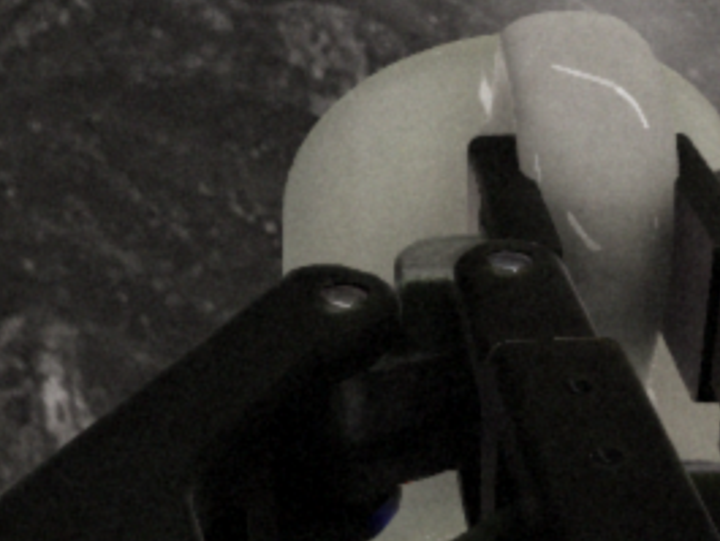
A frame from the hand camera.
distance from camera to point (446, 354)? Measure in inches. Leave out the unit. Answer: 5
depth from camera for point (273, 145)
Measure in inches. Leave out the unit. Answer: 15
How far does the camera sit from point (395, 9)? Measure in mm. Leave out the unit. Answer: 395
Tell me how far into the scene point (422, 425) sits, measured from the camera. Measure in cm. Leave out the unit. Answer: 12
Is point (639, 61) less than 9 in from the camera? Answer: yes
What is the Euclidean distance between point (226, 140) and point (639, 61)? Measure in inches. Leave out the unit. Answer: 9
